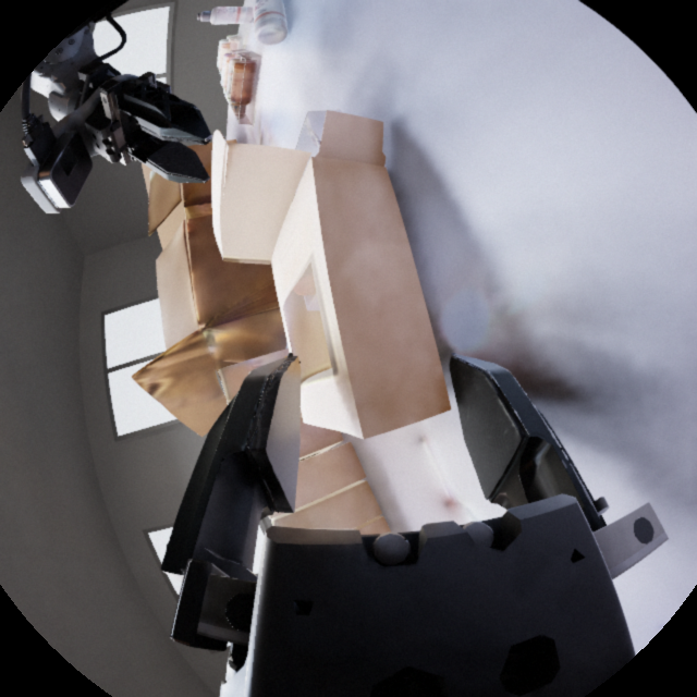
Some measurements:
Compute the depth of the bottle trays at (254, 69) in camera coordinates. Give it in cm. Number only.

20.2

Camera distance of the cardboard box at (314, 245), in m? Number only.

0.097

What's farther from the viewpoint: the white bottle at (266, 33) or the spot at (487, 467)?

white bottle at (266, 33)

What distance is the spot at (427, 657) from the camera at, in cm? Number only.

1.2

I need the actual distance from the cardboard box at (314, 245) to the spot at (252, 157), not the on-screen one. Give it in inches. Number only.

1.8

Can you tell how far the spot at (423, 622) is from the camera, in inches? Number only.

0.6

